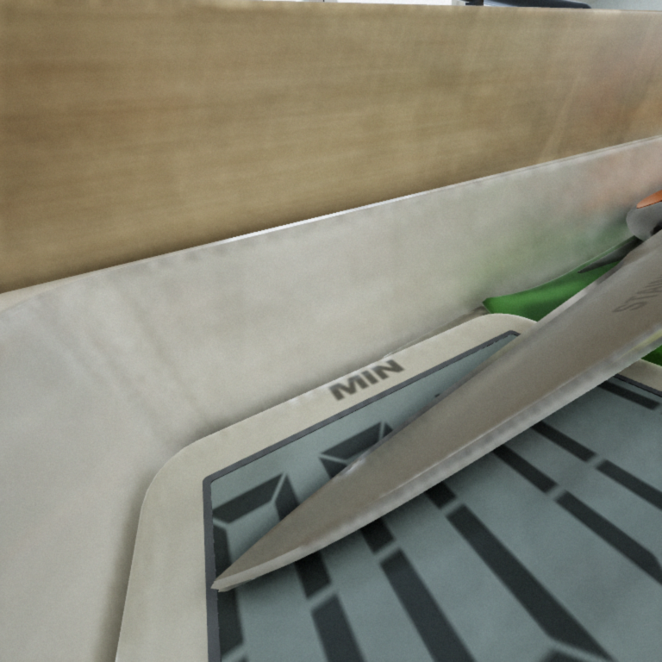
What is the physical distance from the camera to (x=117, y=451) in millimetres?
40

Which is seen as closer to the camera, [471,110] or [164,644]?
[164,644]

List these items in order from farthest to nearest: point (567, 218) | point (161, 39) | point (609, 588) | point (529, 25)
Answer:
point (567, 218), point (529, 25), point (161, 39), point (609, 588)

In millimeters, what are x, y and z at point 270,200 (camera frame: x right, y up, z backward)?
(-15, 31, -61)

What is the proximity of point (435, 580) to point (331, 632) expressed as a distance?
10mm

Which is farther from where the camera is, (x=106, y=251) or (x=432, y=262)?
(x=432, y=262)

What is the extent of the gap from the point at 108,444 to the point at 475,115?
116 millimetres

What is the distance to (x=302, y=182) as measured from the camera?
0.205 feet

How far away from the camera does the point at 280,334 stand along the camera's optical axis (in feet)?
0.208

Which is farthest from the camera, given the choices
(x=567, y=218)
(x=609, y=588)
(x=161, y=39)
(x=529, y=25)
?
(x=567, y=218)

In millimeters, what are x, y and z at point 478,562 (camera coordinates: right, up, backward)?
(14, -22, -24)

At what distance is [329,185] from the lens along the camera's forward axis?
0.215 feet

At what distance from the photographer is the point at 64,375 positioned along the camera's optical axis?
0.037 m

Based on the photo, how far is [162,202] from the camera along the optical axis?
5.3cm

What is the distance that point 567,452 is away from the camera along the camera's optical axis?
3.1 cm

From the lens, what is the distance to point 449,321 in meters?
0.086

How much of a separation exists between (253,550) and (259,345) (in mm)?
42

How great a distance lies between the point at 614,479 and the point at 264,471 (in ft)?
0.135

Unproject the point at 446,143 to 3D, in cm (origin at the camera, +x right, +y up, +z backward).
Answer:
(3.3, 5.4, -7.4)

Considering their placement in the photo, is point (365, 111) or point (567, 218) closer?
point (365, 111)

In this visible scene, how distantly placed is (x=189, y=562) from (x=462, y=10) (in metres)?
0.118

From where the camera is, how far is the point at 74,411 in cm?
3.5

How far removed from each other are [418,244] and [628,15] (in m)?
0.107
